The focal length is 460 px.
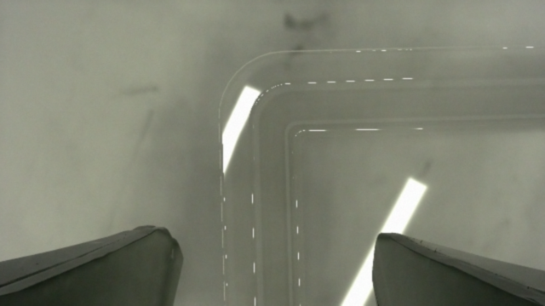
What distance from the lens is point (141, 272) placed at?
0.085m

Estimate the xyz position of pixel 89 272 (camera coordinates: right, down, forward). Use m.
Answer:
(-0.025, 0.016, 0.062)

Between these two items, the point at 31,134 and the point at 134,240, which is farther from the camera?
the point at 31,134

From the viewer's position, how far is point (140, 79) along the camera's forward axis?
14.2cm

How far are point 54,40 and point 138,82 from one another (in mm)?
29

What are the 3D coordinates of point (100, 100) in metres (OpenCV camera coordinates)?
(-0.054, -0.016, 0.142)

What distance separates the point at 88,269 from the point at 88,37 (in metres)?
0.100

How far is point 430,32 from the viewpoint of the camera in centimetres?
14.3

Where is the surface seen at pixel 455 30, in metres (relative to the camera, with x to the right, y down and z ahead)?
(0.057, -0.039, 0.144)

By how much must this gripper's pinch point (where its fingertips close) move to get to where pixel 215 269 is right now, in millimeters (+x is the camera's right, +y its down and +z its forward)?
(-19, 21, 40)

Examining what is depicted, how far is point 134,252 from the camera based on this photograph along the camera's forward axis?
0.266ft

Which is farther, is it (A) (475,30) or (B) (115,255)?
(A) (475,30)

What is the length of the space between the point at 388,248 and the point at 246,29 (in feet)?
0.268

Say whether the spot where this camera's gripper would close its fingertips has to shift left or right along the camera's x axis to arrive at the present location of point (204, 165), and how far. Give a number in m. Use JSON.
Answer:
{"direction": "left", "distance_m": 0.022}

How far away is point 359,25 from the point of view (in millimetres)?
143

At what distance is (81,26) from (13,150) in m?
0.044

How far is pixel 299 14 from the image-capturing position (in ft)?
0.468

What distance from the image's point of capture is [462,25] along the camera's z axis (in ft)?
0.471

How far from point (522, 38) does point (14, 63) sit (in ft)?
0.521

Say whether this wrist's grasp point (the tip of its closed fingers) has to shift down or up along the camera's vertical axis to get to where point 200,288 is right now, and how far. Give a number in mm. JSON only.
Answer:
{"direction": "down", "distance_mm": 27}

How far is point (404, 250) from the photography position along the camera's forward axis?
0.280ft

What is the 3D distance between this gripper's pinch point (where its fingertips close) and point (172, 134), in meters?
0.055

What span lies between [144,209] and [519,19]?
133 millimetres

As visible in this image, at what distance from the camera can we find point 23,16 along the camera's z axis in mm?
141
